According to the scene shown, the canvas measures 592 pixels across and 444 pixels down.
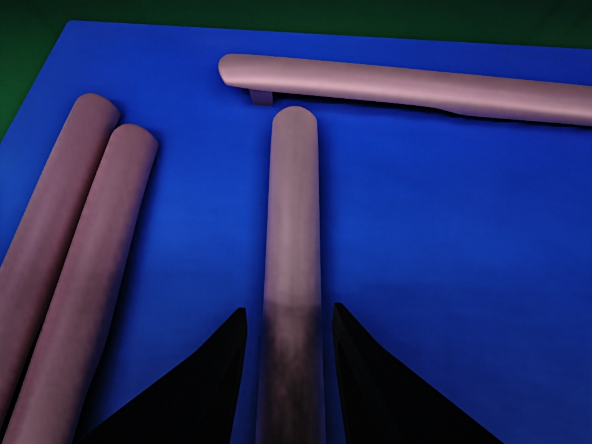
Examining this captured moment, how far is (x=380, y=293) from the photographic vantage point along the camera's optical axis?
13.1 centimetres

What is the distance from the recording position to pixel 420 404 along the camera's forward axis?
5.1cm

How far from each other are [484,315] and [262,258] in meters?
0.11

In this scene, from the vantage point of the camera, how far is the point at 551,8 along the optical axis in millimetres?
206

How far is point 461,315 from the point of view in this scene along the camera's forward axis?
0.418 feet

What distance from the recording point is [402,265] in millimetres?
136

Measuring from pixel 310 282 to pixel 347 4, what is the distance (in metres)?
0.23

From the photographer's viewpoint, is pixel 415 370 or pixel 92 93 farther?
pixel 92 93

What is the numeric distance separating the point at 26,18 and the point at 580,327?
0.42m

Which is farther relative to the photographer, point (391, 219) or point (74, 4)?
point (74, 4)

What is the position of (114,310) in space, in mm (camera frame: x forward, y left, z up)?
(130, 92, -45)

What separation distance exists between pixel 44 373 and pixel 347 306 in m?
0.13

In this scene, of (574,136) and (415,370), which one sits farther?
(574,136)

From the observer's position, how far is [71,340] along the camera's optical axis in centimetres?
11.0

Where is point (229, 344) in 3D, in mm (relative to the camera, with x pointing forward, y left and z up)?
(83, 21, -39)

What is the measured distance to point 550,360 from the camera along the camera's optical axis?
12.0cm

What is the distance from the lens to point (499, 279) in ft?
0.44
